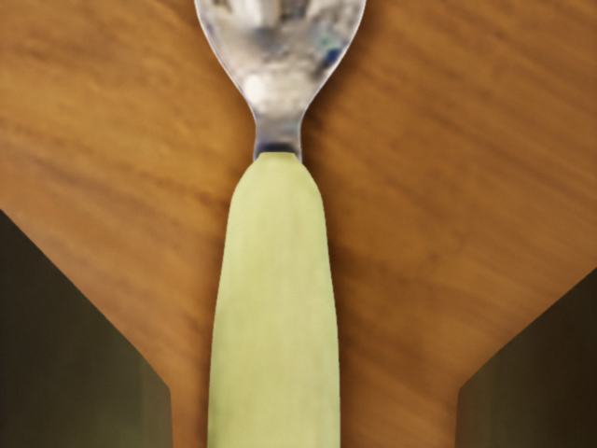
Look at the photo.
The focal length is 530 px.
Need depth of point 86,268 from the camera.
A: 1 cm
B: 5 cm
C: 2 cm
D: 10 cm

D

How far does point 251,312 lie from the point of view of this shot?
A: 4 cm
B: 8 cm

B

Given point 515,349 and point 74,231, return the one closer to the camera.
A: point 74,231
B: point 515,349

B

